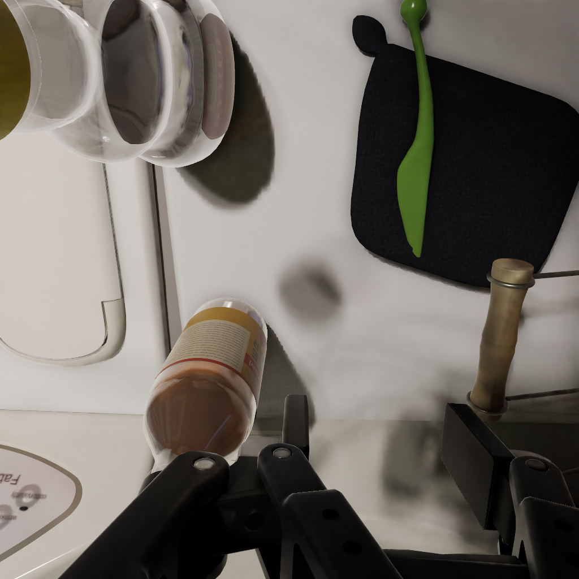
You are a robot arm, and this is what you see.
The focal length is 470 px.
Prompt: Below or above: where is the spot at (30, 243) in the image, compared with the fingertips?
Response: Above.

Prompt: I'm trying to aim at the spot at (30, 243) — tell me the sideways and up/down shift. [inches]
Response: Left: 8.8 inches, up: 1.7 inches.

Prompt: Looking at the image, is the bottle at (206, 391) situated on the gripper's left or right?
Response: Left.

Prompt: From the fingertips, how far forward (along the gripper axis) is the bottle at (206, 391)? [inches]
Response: 3.6 inches.

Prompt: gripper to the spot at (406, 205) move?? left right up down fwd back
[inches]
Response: Right: 2.0 inches, up: 2.9 inches, forward: 7.0 inches.

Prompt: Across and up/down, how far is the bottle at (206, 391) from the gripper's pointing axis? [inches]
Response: Left: 3.0 inches, down: 1.1 inches.

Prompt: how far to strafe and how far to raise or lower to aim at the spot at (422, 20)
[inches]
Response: Right: 2.1 inches, up: 7.4 inches.

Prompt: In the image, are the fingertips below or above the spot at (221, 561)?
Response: Above.

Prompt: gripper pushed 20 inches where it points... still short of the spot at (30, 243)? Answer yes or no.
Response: No.

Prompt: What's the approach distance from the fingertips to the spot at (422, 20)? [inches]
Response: 6.8 inches.

